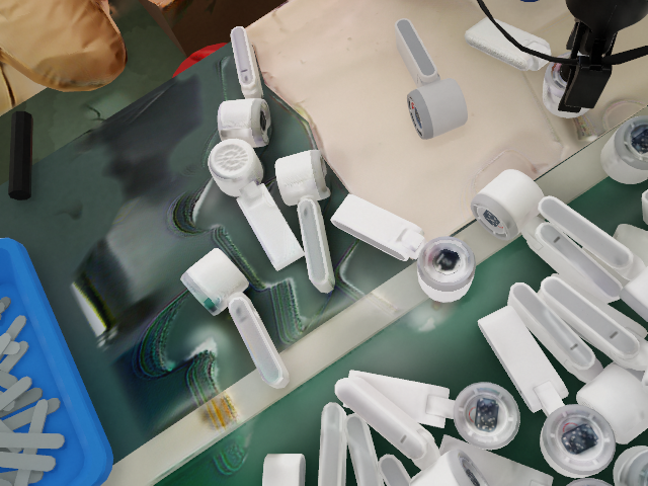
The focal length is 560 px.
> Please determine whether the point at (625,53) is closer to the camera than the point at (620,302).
Yep
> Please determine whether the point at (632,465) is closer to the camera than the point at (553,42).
Yep
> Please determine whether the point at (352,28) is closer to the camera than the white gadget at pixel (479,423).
Nope
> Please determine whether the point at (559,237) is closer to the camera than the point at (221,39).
Yep
